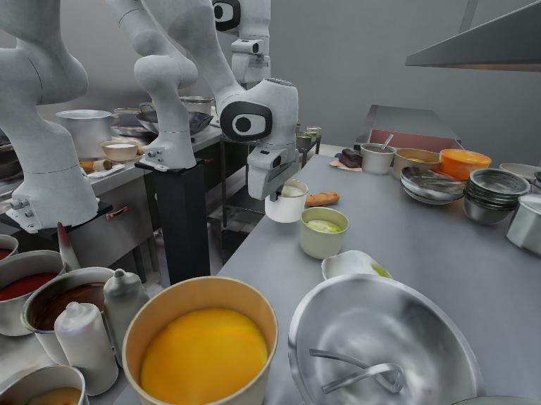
Taking depth into account, what's the distance between pixel (165, 267) and pixel (436, 222), in centimetres? Tell me briefly.
Close to 140.8 centimeters.
Checking: how far is pixel (298, 188) from pixel (75, 86), in centimetres? Tell me briefly.
Roughly 60.8 centimeters.
Report the point-to-point distance between pixel (95, 217) and pixel (210, 156). Give it in centimetres. Tell me briefly.
About 135.2 centimeters apart.
